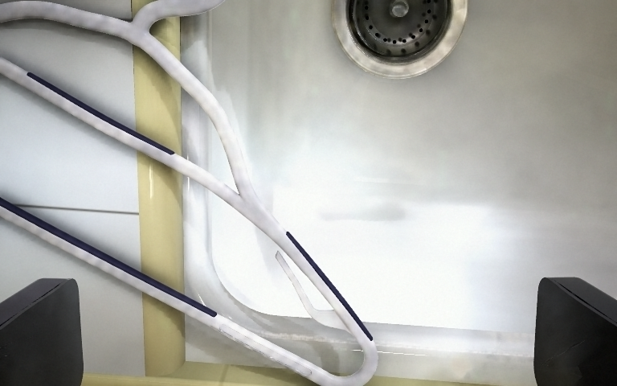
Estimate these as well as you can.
[INFO] fingers to the white hanger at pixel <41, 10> forward along the gripper's axis: 18.3 centimeters
[INFO] end effector tip to the spot at pixel <537, 142> distance: 41.1 centimeters
[INFO] the spot at pixel <228, 339> axial distance ahead of gripper: 23.0 centimeters
[INFO] fingertip line-up move for the white hanger: 14.1 centimeters left; 9.2 centimeters up
